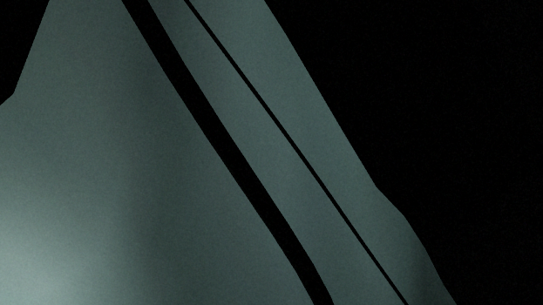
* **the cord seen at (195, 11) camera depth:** 71.2 centimeters.
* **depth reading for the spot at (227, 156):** 56.8 centimeters.
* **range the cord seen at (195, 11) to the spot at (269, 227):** 18.8 centimeters.
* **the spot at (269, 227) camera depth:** 59.8 centimeters.
